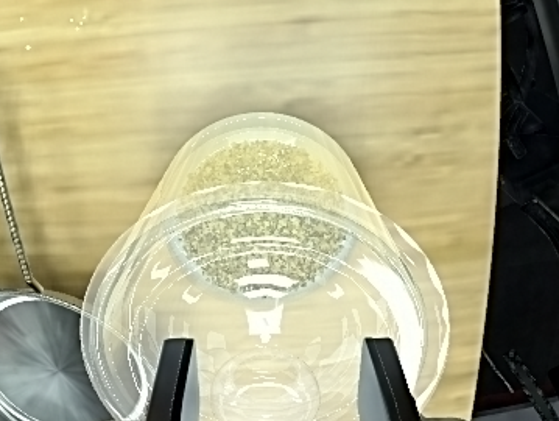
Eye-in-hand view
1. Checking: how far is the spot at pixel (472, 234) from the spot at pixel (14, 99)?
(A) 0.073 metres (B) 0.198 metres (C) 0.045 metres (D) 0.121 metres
B
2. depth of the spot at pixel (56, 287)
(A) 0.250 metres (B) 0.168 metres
A
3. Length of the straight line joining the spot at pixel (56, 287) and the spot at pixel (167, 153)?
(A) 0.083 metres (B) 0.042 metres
A
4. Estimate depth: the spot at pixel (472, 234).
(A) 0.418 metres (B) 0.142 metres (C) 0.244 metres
C
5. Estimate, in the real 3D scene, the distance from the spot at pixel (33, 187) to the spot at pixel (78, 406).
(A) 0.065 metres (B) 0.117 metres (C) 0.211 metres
B
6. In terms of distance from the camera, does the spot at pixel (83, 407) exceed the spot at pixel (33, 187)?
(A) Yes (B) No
A
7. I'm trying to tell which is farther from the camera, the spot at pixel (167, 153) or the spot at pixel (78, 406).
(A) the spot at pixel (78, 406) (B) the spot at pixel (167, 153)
A
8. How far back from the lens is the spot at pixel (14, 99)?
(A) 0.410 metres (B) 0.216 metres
B
